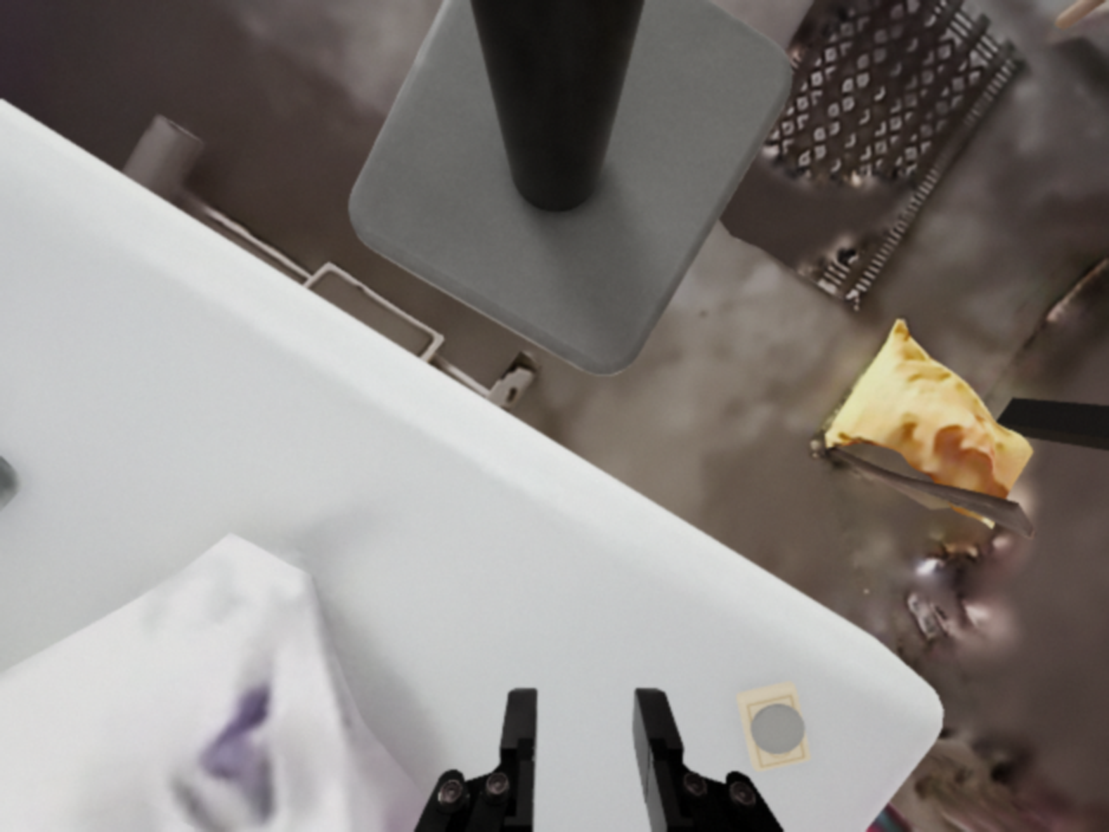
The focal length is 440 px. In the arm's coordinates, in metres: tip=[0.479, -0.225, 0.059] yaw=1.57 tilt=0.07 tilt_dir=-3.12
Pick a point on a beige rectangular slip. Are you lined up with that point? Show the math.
Beige rectangular slip: at (763, 758)
Spot straight below the gripper: (575, 589)
Offset right in the picture: about 0.083 m
Offset up in the picture: about -0.075 m
Picture right, in the arm's axes = (cos(yaw), sin(yaw)) = (cos(1.57), sin(1.57)) = (0.001, 1.000)
Picture up, in the arm's axes = (-sin(yaw), cos(yaw)) = (-1.000, 0.001)
Move = offset right * picture right + offset up * picture up = 0.083 * (0.001, 1.000) + (-0.075) * (-1.000, 0.001) = (0.075, 0.083) m
Goal = tip + move = (0.479, -0.225) + (0.075, 0.083) = (0.554, -0.142) m
Length of the move = sqrt(0.075^2 + 0.083^2) = 0.112 m
Lined up (within 0.02 m)? 0.112 >= 0.02, so no
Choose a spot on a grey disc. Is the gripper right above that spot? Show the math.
Grey disc: at (777, 734)
Spot straight below the gripper: (575, 589)
Offset right in the picture: about 0.087 m
Offset up in the picture: about -0.062 m
Picture right, in the arm's axes = (cos(yaw), sin(yaw)) = (cos(1.57), sin(1.57)) = (0.001, 1.000)
Picture up, in the arm's axes = (-sin(yaw), cos(yaw)) = (-1.000, 0.001)
Move = offset right * picture right + offset up * picture up = 0.087 * (0.001, 1.000) + (-0.062) * (-1.000, 0.001) = (0.062, 0.087) m
Goal = tip + move = (0.479, -0.225) + (0.062, 0.087) = (0.541, -0.138) m
Length of the move = sqrt(0.062^2 + 0.087^2) = 0.107 m
Lined up (within 0.02 m)? 0.107 >= 0.02, so no
